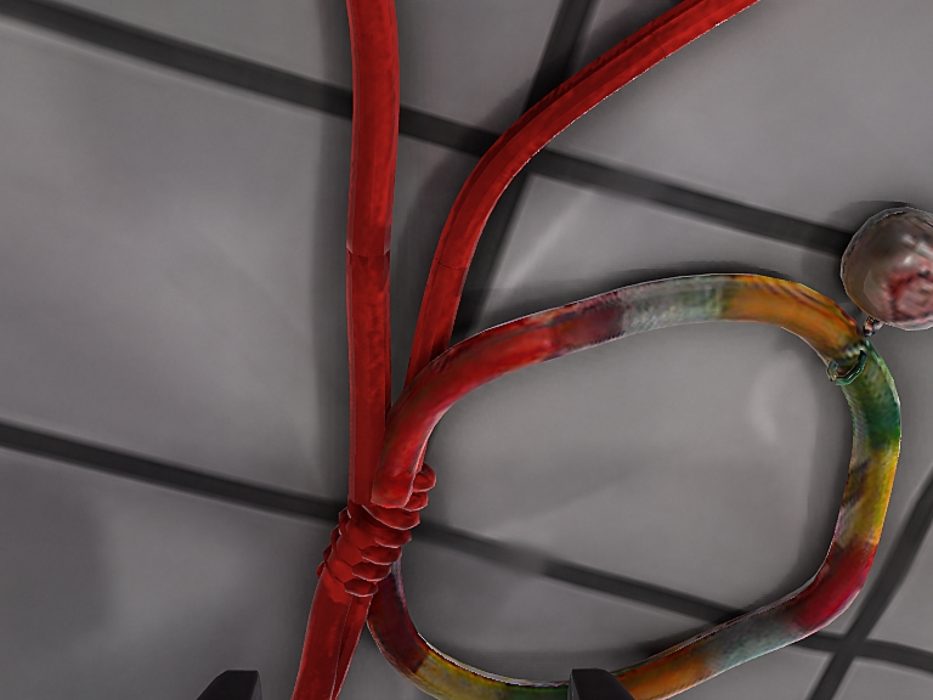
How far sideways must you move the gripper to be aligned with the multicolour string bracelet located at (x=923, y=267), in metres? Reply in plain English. For the fingers to line up with the multicolour string bracelet located at (x=923, y=267), the hand should shift 0.040 m right.
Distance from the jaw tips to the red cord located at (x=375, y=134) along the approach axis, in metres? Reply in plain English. In the gripper's forward direction, the gap from the tips to the red cord located at (x=375, y=134) measures 0.016 m.
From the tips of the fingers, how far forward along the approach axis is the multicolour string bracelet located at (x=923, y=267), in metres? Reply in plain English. In the pointing direction, the distance still to close between the jaws and the multicolour string bracelet located at (x=923, y=267) is 0.016 m.
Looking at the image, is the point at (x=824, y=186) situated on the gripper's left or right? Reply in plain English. The lateral correction needed for the point at (x=824, y=186) is to the right.
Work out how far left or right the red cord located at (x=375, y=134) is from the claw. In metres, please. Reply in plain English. Centering the tool tip on the red cord located at (x=375, y=134) calls for a sideways translation of 0.003 m left.
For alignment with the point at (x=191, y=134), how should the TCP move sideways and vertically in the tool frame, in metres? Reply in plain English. The sideways and vertical offset from the gripper's axis to the point at (x=191, y=134) is 0.018 m left and 0.042 m up.
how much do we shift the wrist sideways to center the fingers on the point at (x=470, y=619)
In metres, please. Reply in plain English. To be in line with the point at (x=470, y=619), the fingertips should slide 0.005 m right.
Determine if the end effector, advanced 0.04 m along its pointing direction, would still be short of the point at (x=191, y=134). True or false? False
